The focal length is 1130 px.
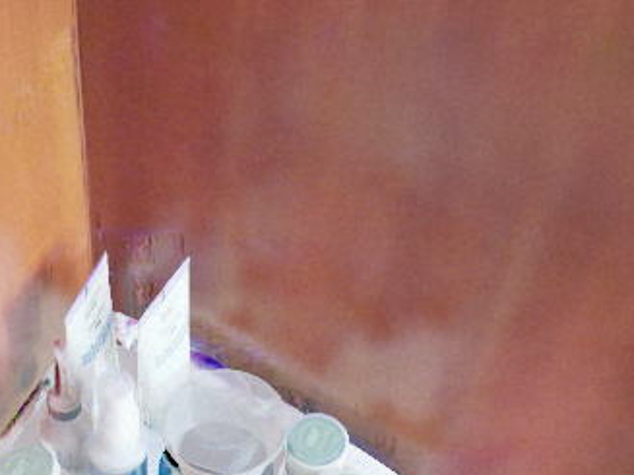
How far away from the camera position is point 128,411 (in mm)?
522

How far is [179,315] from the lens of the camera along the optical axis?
543mm

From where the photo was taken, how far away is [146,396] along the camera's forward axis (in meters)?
0.555

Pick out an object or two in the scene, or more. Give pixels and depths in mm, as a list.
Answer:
- clear plastic cup [251,419]: 549 mm

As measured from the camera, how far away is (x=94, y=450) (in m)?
0.539

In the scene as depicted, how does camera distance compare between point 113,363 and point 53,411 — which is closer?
point 53,411

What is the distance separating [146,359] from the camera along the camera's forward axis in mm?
530

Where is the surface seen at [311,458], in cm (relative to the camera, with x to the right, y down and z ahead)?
(-0.3, 10.6, 54.4)

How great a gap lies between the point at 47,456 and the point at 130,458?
0.038 metres

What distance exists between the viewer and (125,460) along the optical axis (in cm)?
53.7

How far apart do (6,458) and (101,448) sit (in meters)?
0.043

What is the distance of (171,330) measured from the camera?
539 mm

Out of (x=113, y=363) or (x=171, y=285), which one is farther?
(x=113, y=363)

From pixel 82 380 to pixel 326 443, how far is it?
0.395ft

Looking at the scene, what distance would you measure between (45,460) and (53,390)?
0.032 m

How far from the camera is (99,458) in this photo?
53.7 cm

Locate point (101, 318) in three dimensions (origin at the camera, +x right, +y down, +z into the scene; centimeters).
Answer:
(-10.2, 3.9, 54.1)
